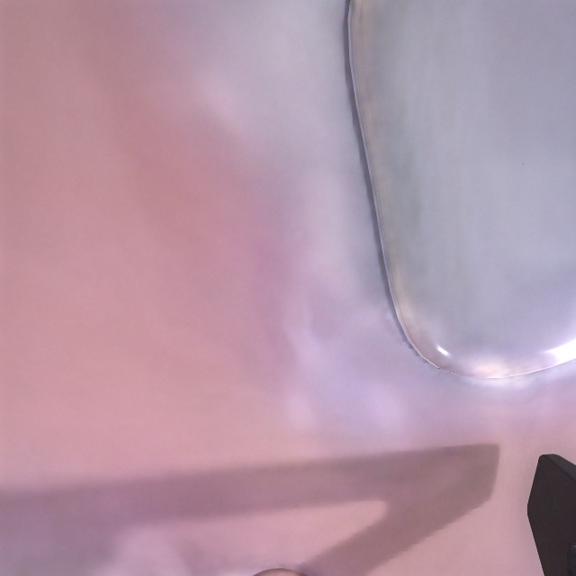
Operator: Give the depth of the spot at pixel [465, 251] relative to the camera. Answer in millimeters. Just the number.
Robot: 87
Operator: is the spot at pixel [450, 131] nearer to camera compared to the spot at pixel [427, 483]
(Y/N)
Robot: Y
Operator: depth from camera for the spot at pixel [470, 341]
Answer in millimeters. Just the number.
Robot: 95
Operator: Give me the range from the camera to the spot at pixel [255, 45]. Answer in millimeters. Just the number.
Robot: 73
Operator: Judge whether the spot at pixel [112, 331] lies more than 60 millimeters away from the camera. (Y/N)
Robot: Y
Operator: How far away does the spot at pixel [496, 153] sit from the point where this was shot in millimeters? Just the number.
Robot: 82
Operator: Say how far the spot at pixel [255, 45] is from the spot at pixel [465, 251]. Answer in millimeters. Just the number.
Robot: 40
